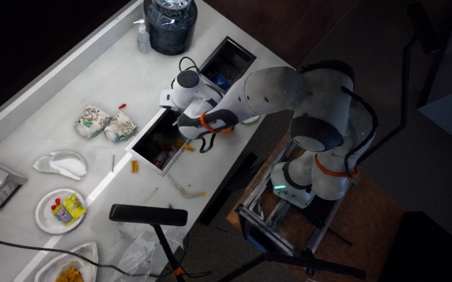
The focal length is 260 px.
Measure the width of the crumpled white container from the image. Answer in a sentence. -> It's about 0.085m across.
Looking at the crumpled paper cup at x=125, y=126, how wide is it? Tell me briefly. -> Probably around 0.116m.
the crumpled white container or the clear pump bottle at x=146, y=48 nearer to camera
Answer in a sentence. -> The crumpled white container sits closer.
